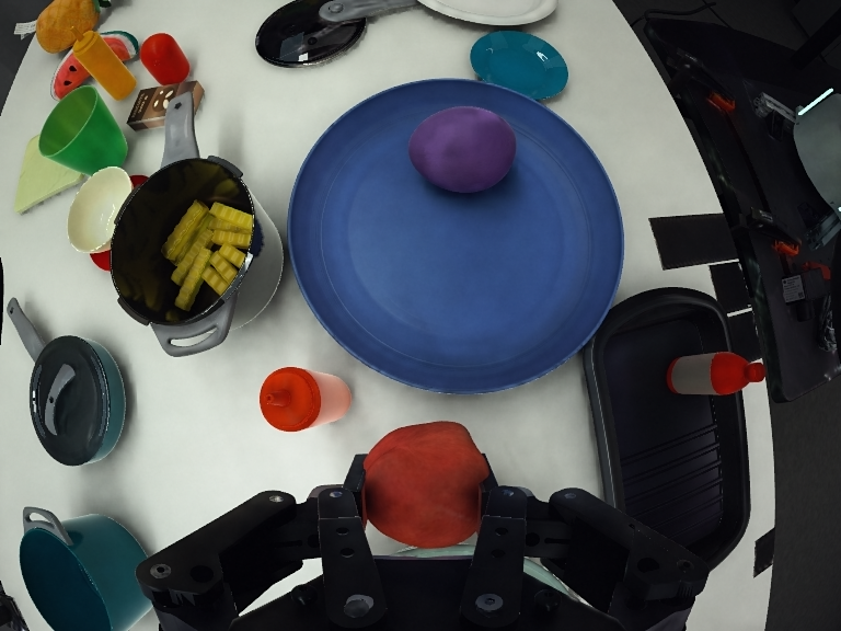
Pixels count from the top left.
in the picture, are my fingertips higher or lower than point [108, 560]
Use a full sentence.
The fingertips are higher in the picture.
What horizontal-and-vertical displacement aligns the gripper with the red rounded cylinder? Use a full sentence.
Lining the jaws up with the red rounded cylinder requires a translation of 251 millimetres to the left and 318 millimetres up.
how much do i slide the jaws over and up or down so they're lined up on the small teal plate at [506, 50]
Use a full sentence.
To point right at the small teal plate at [506, 50], I need to shift 86 millimetres to the right and 322 millimetres up.
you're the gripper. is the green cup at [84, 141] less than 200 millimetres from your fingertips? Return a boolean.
False
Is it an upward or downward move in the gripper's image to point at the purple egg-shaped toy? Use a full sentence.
In this camera frame, the fingers aim at the purple egg-shaped toy once they move up.
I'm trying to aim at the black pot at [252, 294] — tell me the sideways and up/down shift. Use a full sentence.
For the TCP to aim directly at the black pot at [252, 294], the required in-plane correction is 112 millimetres to the left and 75 millimetres up.
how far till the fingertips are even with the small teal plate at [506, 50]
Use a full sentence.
Measured along the approach axis, the fingertips are short of the small teal plate at [506, 50] by 200 millimetres.
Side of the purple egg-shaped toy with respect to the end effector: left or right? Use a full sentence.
Relative to the end effector, the purple egg-shaped toy falls on the right.
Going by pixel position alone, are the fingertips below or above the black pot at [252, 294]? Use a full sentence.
In the image, the fingertips are below the black pot at [252, 294].
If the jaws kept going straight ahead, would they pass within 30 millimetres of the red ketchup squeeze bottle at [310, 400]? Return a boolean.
False
